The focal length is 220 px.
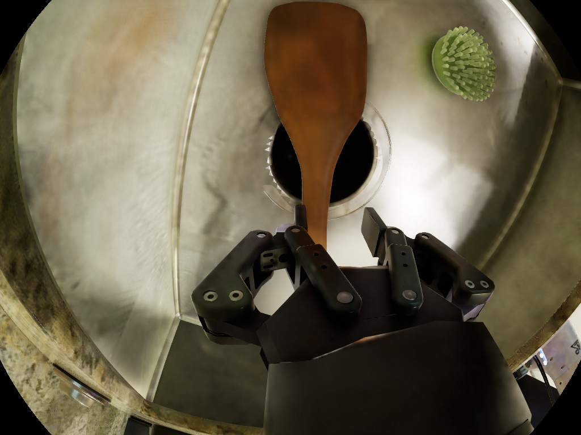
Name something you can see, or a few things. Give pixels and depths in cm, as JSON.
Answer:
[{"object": "wooden spatula", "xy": [323, 88], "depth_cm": 14.0}, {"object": "green scrubber", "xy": [462, 71], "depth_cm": 10.7}]

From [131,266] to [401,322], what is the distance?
15.7 centimetres

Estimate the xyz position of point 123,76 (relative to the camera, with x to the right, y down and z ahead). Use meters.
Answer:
(-0.071, -0.060, 0.062)

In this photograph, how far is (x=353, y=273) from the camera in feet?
0.30

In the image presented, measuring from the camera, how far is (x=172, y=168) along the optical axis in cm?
15.7

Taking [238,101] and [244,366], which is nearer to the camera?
[238,101]

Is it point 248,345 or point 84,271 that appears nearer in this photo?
point 84,271

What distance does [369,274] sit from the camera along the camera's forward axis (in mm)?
91

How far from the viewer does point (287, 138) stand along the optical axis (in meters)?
0.18

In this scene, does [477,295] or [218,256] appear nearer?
[477,295]

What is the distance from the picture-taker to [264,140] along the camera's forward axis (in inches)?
6.49

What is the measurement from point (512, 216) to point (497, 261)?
0.06 meters

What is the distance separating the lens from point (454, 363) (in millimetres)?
27

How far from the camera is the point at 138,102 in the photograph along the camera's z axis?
0.271 feet

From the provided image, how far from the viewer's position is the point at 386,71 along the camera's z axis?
13.6cm

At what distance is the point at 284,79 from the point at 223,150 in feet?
0.24

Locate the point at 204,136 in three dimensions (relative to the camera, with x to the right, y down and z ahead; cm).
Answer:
(-6.7, -6.4, 15.7)
